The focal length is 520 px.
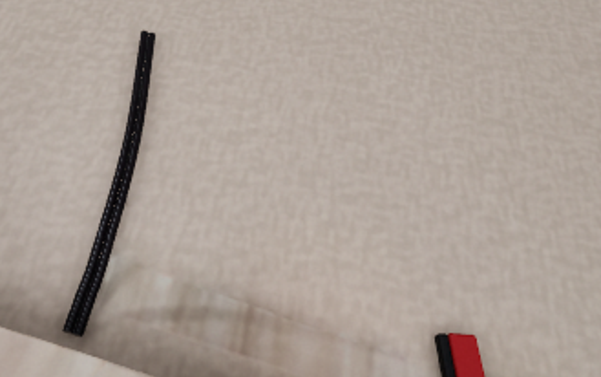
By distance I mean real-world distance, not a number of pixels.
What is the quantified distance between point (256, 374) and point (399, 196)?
0.356 feet

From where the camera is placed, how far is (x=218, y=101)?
0.266 meters

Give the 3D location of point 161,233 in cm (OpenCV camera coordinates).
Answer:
(-6.2, 2.0, 22.4)

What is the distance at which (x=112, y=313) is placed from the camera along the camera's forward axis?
20.3 cm

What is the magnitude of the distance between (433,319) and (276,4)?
195mm

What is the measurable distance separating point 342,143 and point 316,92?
0.034 metres

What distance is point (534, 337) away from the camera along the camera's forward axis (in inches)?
9.52

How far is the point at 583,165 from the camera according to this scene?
0.296 metres

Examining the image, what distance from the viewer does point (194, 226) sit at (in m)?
0.230

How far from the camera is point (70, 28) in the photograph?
0.883 feet

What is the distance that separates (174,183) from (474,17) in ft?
0.723

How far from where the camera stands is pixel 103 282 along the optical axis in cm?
20.8

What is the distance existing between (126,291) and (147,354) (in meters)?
0.026

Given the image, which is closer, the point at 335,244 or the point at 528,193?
the point at 335,244

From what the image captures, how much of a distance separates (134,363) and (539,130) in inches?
9.36

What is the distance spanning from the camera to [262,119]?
0.875 ft

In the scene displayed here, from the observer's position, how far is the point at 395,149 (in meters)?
0.276

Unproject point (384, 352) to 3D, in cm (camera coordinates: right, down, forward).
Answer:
(3.1, 6.5, 22.3)

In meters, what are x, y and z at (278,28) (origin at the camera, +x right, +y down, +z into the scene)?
(-0.014, -0.094, 0.302)
